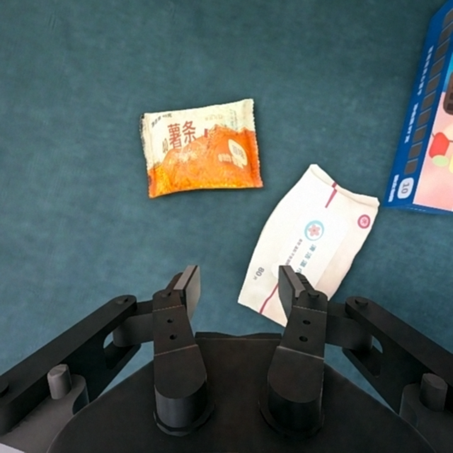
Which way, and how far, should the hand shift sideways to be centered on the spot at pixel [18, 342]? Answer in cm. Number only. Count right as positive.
-29.3

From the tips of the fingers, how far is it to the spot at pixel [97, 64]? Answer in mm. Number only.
318

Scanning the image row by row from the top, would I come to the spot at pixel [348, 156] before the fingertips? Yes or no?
Yes.

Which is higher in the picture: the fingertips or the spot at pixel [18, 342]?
The fingertips.

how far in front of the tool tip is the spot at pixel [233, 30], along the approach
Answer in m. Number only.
0.172

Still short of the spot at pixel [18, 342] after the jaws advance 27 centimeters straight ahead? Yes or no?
No.

